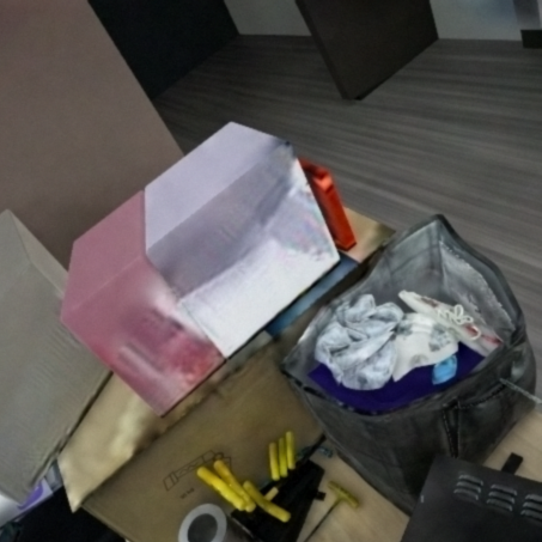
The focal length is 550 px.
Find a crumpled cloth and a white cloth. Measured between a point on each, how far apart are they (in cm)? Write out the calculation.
Crumpled cloth: pixel (372, 355), depth ≈ 94.2 cm
White cloth: pixel (410, 346), depth ≈ 94.0 cm
Offset in the image plane ≈ 6.7 cm
Depth offset = 94.2 − 94.0 = 0.2 cm
Distance = √(offset in the image plane² + depth offset²) = √(6.7² + 0.2²) = 6.7 cm
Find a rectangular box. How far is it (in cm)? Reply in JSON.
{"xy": [239, 231], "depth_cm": 88.0}
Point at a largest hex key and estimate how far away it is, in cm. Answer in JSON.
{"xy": [231, 493], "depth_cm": 95.7}
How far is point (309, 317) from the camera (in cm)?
102.8
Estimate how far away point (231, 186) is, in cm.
83.8
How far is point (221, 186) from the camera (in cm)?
84.5
